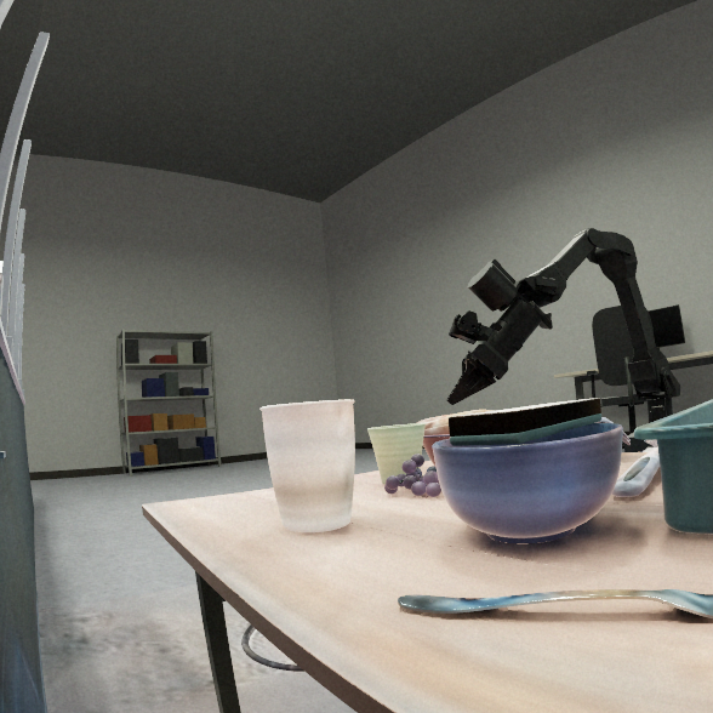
### Is the gap between the camera and the white cup at (311, 450) smaller than 900 millimetres? Answer yes or no.
Yes.

### Depth-wise, the surface at (355, 501) or the surface at (461, 455): which comes first?
The surface at (461, 455).

### From where the camera sits, does the surface at (280, 600) lie nearer than the surface at (150, 520)? Answer yes or no.
Yes.

### Is the separation between the surface at (650, 682) and the camera under 200 millimetres? Answer yes or no.
Yes.

### Please tell me the depth of the surface at (652, 432) as seen from the camera.
225 millimetres.

### What's the z-distance of the surface at (386, 697) from the camera?
120 millimetres.

